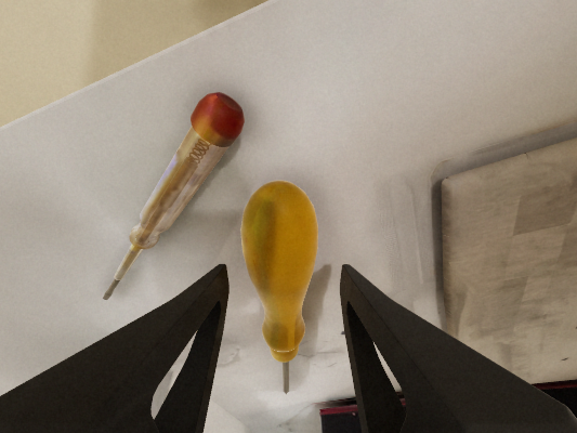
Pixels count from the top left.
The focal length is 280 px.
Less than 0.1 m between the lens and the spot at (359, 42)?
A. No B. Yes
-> B
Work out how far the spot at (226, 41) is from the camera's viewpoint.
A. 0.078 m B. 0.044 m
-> A
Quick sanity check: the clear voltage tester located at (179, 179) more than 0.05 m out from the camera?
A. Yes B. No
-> A
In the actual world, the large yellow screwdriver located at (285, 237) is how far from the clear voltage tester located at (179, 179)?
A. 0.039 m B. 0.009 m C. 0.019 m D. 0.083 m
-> A
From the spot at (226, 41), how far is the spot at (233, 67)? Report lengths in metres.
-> 0.007 m
